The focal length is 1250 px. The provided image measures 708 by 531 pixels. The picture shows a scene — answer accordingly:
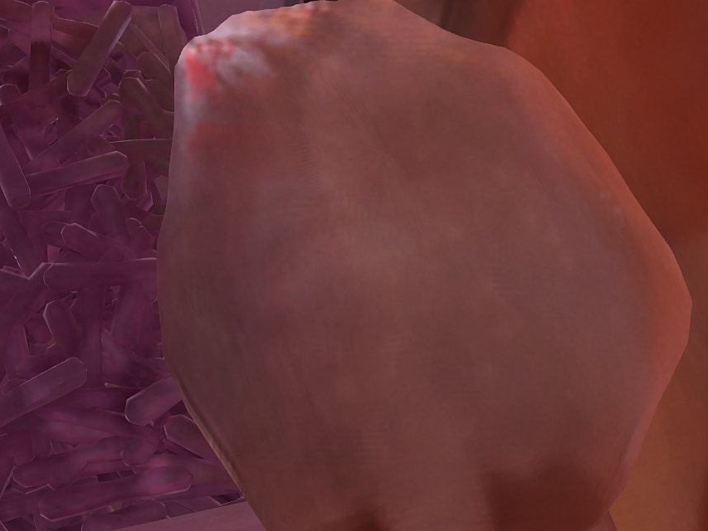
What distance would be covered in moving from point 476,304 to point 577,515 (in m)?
0.06

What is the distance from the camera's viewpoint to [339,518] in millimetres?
304

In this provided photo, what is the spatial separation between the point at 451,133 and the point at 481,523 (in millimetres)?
107

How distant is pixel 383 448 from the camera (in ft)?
1.00

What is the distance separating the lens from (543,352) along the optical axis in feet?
1.06

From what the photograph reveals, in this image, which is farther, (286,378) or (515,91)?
(515,91)

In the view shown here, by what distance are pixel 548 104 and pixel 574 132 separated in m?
0.01

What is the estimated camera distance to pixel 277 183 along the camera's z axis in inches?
12.88

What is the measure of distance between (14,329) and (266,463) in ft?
0.47

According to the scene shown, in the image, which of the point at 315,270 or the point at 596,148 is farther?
the point at 596,148

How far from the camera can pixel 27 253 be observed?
43.3 centimetres

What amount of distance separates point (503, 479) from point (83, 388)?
0.16m

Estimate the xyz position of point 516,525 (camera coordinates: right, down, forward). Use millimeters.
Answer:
(42, 67, 321)

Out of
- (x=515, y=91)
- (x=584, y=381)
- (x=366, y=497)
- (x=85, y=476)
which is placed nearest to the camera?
(x=366, y=497)

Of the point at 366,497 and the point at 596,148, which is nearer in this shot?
the point at 366,497

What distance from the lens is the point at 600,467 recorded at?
334mm

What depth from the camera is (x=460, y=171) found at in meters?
0.34

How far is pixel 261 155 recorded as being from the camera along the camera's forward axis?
33.5cm

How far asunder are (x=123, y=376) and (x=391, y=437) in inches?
5.60

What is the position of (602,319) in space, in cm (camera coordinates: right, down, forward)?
(6.8, 1.5, 33.9)

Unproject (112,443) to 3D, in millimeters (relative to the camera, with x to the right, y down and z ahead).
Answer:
(-78, 58, 404)

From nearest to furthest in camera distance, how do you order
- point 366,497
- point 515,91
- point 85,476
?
point 366,497 → point 515,91 → point 85,476

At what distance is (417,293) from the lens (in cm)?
32.1
